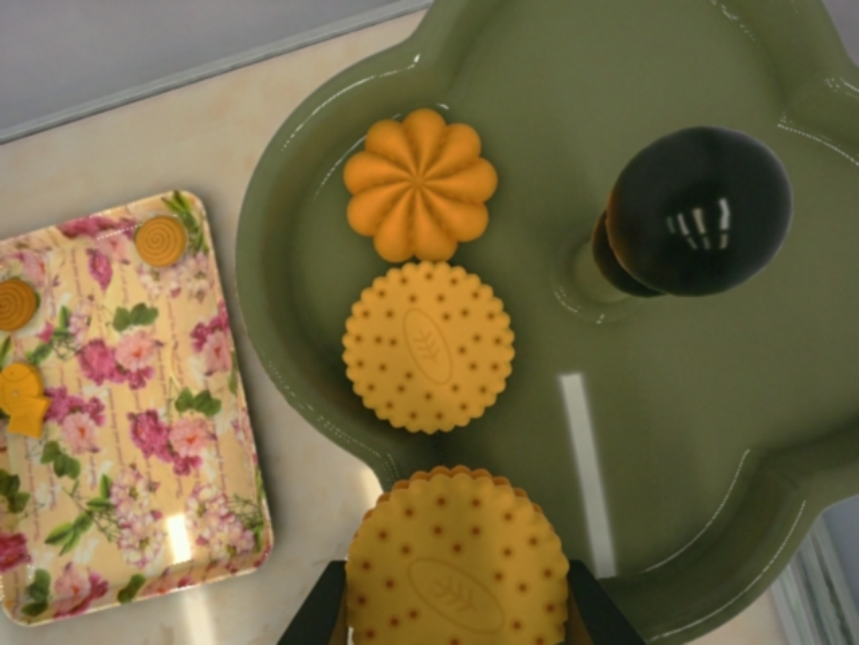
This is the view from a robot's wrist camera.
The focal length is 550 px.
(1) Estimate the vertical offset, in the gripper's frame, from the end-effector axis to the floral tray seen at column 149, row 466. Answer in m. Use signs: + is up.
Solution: -0.193
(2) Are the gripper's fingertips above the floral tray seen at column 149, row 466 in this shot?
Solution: no
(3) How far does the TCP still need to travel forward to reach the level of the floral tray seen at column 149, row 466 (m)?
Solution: 0.240
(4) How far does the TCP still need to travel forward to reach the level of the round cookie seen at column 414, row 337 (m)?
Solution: 0.050
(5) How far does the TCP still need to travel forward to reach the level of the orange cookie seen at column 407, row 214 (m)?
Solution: 0.072
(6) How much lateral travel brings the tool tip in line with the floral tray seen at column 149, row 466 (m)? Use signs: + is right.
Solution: -0.220
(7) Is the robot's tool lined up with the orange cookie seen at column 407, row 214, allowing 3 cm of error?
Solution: no
